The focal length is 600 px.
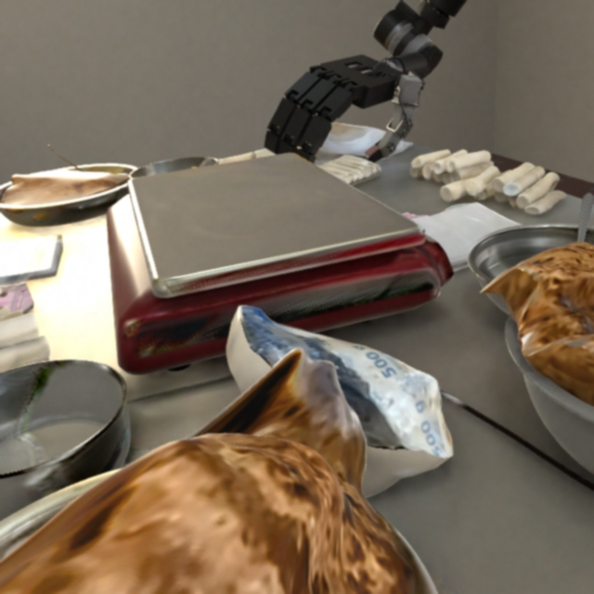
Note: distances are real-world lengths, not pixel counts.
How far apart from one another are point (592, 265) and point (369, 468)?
0.658 ft

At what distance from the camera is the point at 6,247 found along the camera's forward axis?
824 mm

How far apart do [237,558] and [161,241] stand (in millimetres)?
364

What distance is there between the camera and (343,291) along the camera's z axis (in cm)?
49.4

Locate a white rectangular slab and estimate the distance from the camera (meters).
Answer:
[30,258], 0.786 meters

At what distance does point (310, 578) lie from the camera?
0.225 meters

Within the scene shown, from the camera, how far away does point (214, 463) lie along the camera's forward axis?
21.9 cm

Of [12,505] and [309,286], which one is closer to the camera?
[12,505]

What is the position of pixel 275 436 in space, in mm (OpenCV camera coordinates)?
(-11, 72, 309)

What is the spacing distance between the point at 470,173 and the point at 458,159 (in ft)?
0.098

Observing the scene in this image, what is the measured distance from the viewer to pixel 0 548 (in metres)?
0.321

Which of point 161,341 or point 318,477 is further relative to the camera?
point 161,341

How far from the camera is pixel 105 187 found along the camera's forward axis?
0.952 m

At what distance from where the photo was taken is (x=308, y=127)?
0.949 m

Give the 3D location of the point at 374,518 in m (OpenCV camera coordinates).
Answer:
(0.038, 0.109, 0.293)

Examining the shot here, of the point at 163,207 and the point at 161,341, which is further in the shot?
the point at 163,207

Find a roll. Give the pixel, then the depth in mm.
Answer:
(519, 187), 770 mm

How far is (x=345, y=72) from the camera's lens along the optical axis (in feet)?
3.277

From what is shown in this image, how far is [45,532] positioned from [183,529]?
51mm
